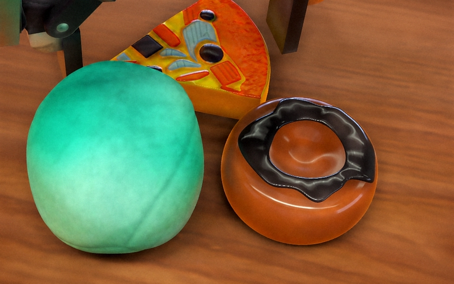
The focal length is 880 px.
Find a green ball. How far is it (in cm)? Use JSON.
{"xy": [148, 145], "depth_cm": 28.9}
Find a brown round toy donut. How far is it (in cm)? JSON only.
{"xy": [258, 161], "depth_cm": 32.5}
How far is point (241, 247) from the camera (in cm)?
33.4
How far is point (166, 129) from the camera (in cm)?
29.5
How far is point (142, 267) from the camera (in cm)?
32.5
